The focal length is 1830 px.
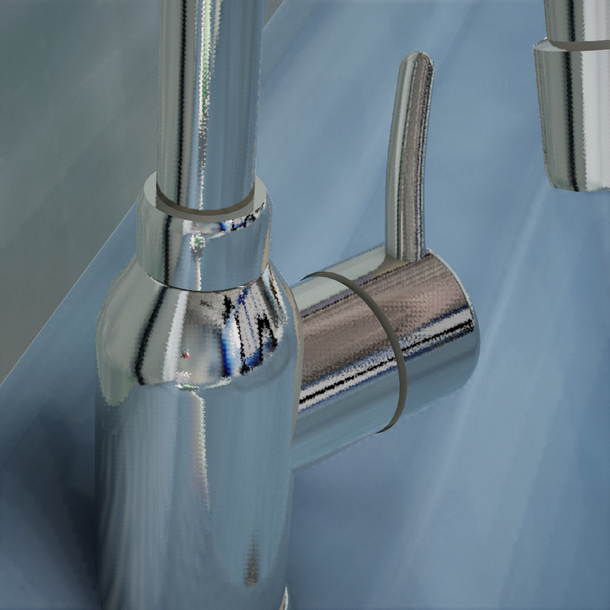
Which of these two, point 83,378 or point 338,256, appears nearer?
point 83,378

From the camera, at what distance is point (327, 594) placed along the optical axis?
1.505 ft

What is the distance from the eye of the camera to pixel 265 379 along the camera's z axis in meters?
0.393

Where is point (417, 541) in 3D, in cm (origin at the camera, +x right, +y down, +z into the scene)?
(3.0, 6.3, 48.2)

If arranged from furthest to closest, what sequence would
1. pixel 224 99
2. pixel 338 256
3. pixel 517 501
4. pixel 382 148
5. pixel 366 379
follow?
pixel 382 148, pixel 338 256, pixel 517 501, pixel 366 379, pixel 224 99

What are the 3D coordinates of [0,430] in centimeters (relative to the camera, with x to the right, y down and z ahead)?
(-7.4, 3.0, 44.0)

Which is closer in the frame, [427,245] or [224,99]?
[224,99]

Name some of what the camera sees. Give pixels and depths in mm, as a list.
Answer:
- chrome tap (223, 330): 386 mm

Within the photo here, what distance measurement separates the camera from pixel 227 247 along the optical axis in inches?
14.92

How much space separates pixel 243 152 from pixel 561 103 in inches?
5.47

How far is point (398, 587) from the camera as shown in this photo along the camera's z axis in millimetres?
466

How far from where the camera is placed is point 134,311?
39.0 cm

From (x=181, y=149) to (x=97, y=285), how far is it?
13.1 centimetres

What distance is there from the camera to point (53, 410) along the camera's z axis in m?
0.451

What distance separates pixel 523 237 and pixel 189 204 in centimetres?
25.4

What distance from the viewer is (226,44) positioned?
0.357 metres

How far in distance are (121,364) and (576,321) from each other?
0.286 metres

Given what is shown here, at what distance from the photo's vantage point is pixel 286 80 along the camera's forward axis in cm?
61.1
